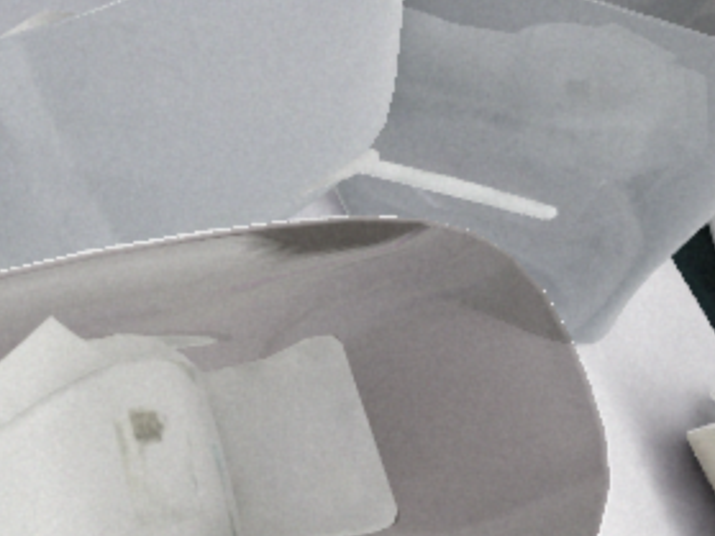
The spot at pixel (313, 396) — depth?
290 millimeters.
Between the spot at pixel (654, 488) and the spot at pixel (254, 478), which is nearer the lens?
The spot at pixel (254, 478).
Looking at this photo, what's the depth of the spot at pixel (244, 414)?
265 millimeters.
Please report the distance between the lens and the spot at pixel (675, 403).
503 millimeters.
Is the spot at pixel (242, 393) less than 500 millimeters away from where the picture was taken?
Yes.
